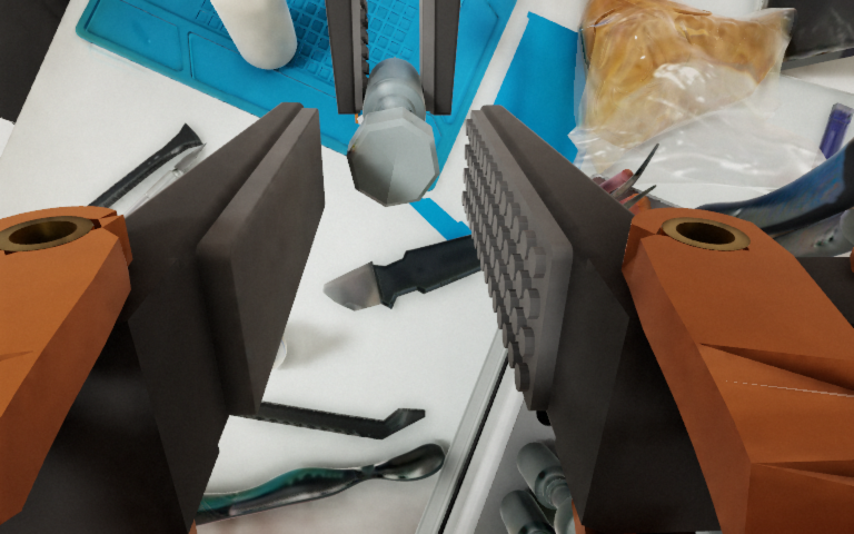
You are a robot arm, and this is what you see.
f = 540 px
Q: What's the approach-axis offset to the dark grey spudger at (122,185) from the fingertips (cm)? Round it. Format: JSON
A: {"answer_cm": 19}
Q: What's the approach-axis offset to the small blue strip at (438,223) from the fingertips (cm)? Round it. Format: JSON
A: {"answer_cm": 19}
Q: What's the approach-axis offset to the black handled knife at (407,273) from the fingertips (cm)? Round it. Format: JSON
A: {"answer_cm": 17}
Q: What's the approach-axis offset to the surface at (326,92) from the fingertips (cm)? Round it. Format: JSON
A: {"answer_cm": 22}
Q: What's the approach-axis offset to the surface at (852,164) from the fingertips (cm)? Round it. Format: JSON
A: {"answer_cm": 4}
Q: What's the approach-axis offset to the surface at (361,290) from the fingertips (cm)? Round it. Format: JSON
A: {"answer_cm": 16}
